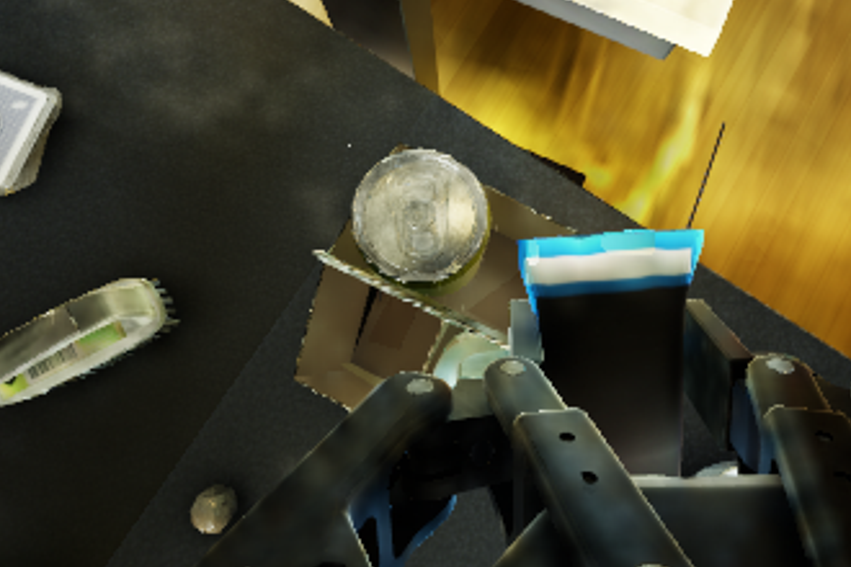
> am I lined up on the can at pixel column 439, row 220 to within 3.6 centimetres
no
> Forward gap along the gripper's pointing direction between gripper tips and the can at pixel column 439, row 220? Write numbers in words.
nine centimetres
> Is the white brush at pixel column 91, row 315 to the gripper's left or to its right?
left
> The white brush at pixel column 91, row 315 — how far ahead of the fingertips along the approach axis? Write numbers in words.
fourteen centimetres
